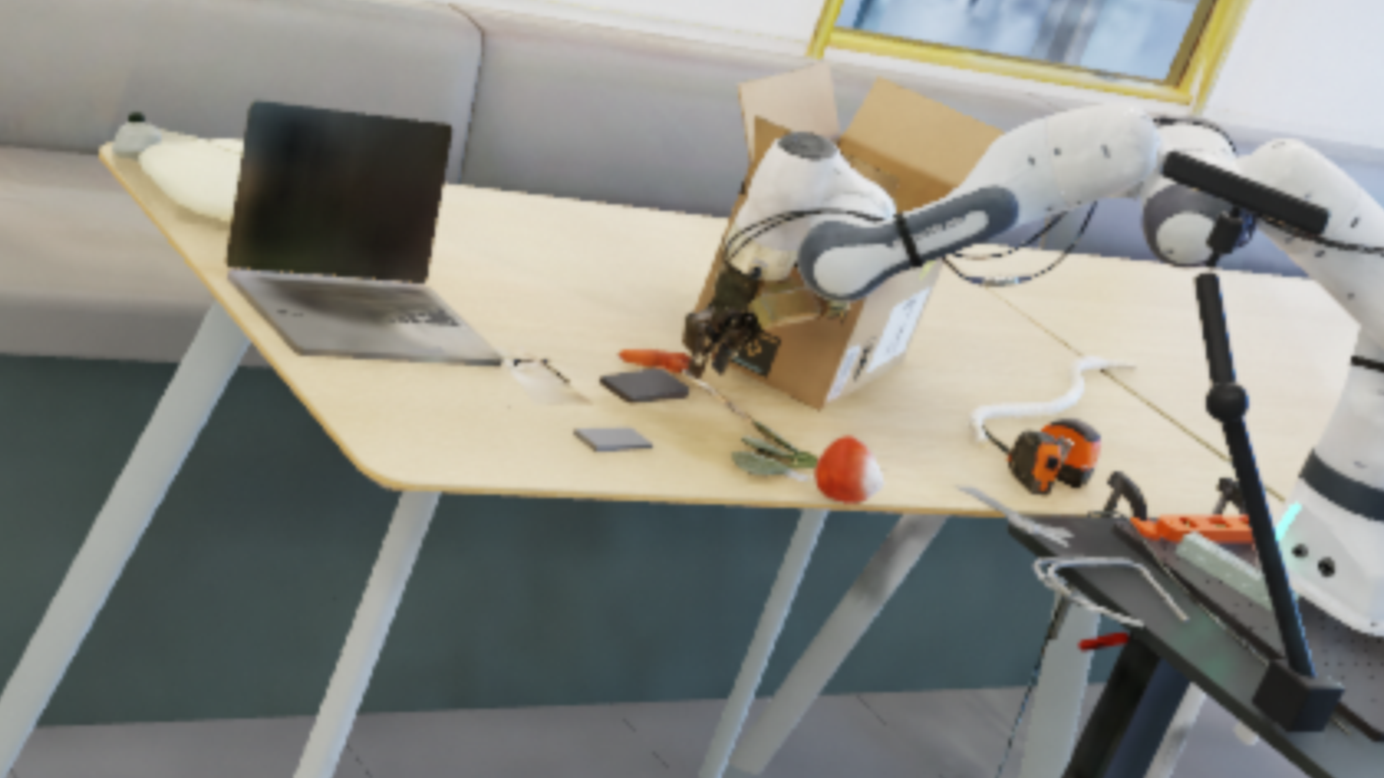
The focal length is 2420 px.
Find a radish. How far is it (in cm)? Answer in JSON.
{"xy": [855, 463], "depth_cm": 283.1}
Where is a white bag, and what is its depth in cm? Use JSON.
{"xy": [212, 179], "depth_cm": 306.7}
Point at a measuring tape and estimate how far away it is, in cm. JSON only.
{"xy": [1039, 469], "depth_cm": 308.5}
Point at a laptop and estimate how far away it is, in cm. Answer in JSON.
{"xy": [383, 212], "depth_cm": 300.9}
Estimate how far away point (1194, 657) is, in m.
2.71
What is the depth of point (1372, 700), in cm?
272.1
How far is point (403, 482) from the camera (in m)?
2.55
